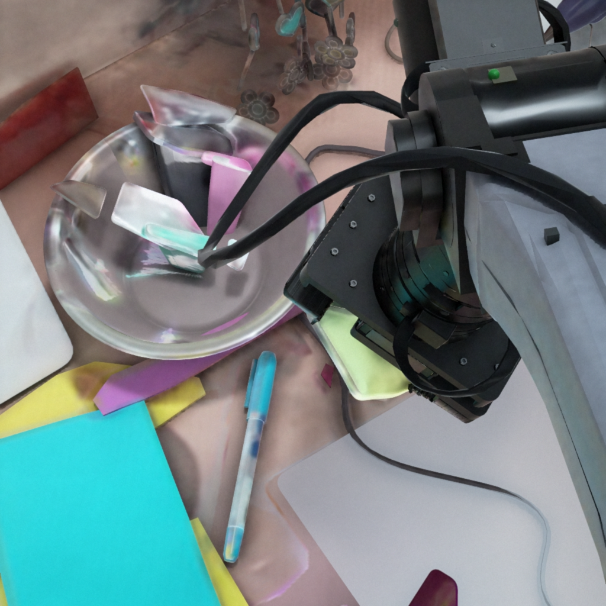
Length of the straight line joining the blue pen at (265,364) and the spot at pixel (292,105)?
(A) 7.9 inches
(B) 5.3 inches
(A) 7.9 inches
Depth of the red strip at (65,121) from the viewer?
(A) 33.6 inches
(B) 17.4 inches
(C) 64.9 inches
(A) 33.6 inches
In this picture, how far from the camera is the blue pen at (265,364)?
(A) 30.0 inches
(B) 17.1 inches
(A) 30.0 inches
